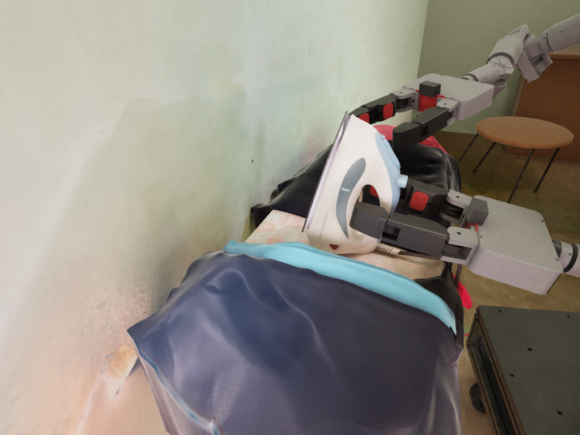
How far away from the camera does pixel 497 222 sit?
0.611m

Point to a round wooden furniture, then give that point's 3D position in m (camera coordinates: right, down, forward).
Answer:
(521, 143), at (1.330, -0.425, 2.206)

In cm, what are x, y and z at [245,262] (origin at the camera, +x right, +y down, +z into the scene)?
(-6.5, 6.6, 55.9)

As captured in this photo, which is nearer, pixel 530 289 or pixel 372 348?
pixel 372 348

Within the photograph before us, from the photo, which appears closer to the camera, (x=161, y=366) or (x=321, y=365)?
(x=321, y=365)

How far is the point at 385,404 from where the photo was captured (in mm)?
442

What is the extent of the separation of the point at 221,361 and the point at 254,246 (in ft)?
0.700

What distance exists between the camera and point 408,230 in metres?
0.574

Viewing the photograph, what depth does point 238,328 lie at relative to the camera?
1.579ft

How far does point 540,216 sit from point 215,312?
1.815ft

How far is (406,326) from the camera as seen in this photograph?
0.511 meters

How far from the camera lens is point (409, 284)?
56.5cm

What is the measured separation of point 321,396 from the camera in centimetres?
43.8

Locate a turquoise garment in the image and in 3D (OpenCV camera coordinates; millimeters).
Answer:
(417,296), at (182, 113, 550)

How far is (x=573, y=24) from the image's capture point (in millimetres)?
998

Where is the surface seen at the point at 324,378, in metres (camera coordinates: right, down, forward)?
(0.040, 0.188, 0.448)

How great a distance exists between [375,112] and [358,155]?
0.331m

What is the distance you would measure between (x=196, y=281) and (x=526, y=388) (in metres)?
0.909

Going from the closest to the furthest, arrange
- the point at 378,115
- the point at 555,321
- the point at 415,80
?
the point at 378,115 → the point at 415,80 → the point at 555,321
